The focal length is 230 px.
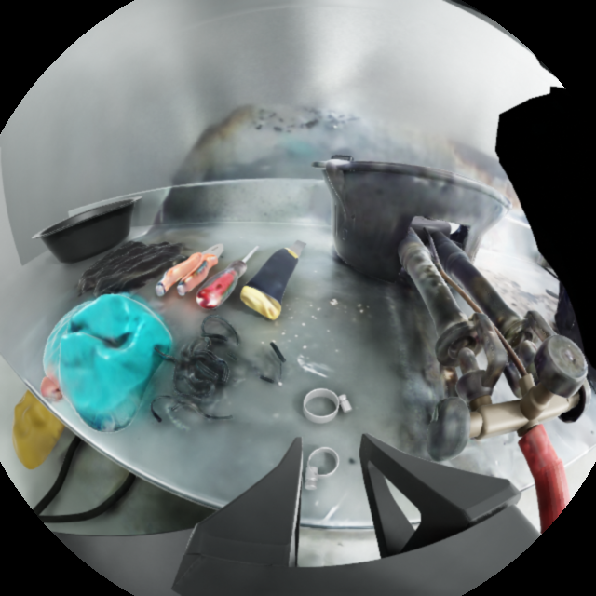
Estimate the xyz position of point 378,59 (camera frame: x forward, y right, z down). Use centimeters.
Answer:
(33.9, 20.0, -59.4)

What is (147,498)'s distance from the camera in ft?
1.09

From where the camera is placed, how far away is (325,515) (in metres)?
0.09

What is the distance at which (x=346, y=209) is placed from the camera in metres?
0.31

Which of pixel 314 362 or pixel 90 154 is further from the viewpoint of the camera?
pixel 90 154

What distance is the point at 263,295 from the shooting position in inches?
9.41

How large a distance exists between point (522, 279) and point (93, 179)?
1414 mm

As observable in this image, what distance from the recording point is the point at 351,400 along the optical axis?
160 millimetres

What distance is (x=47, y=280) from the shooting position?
31.9cm

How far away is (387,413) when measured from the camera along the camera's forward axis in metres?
0.15

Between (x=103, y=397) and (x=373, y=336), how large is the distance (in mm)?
246

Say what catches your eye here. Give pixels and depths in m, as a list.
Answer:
- black gas burner (373,228): 0.291 m
- round black container (92,223): 0.365 m
- screwdriver (220,282): 0.249 m
- teal bag (118,343): 0.165 m
- orange handled pliers (201,262): 0.314 m
- thin black scraps (208,354): 0.174 m

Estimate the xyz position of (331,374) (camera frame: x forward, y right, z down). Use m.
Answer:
(0.182, 0.028, 0.062)

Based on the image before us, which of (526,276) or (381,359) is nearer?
(381,359)

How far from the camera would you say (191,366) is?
182 millimetres

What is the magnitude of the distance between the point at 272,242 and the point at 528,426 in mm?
457

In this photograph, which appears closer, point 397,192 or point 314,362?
point 314,362

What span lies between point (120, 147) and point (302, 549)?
4.045ft
